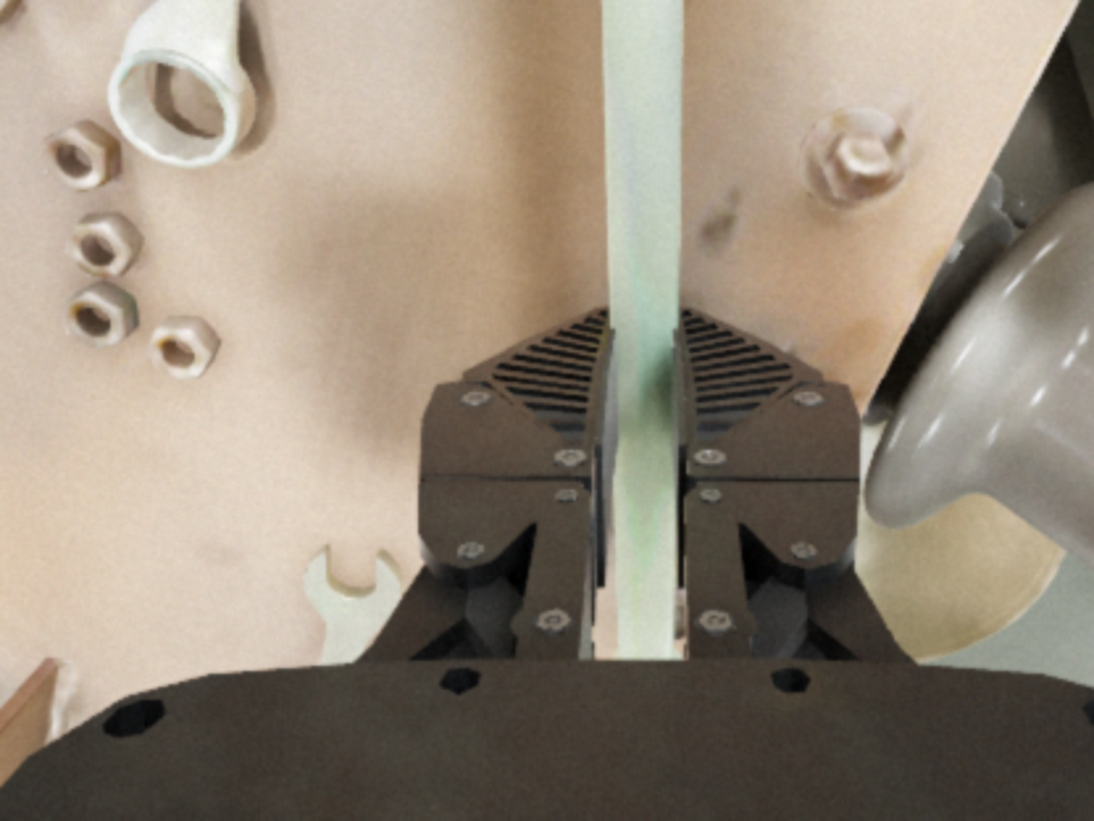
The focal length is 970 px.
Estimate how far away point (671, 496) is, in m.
0.211
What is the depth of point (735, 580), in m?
0.108
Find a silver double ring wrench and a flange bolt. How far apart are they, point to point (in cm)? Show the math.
Silver double ring wrench: at (201, 38), depth ≈ 19.2 cm
Flange bolt: at (861, 159), depth ≈ 21.1 cm
Gap in the image plane ≈ 13.6 cm
Depth gap = 21.1 − 19.2 = 1.9 cm
Distance = √(gap in the image plane² + depth gap²) = √(13.6² + 1.9²) = 13.7 cm
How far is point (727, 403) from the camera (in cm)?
15.7
